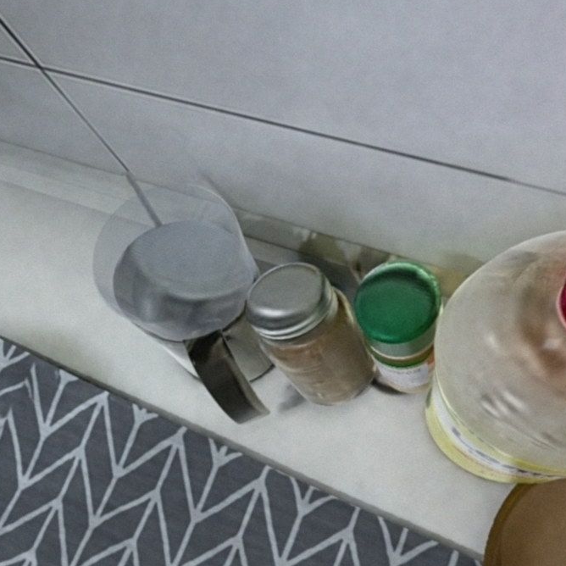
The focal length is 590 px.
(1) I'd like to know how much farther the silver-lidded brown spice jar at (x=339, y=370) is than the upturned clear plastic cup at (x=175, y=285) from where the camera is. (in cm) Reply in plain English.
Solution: Measured from the camera, the silver-lidded brown spice jar at (x=339, y=370) sits behind the upturned clear plastic cup at (x=175, y=285) by 5.8 cm.
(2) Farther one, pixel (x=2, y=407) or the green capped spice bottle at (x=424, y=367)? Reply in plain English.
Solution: Between pixel (x=2, y=407) and the green capped spice bottle at (x=424, y=367), the object deeper in the scene is pixel (x=2, y=407).
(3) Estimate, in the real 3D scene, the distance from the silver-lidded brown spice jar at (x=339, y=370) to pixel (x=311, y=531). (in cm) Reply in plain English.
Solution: Taking depth into account, the silver-lidded brown spice jar at (x=339, y=370) and pixel (x=311, y=531) are 9.3 cm apart.
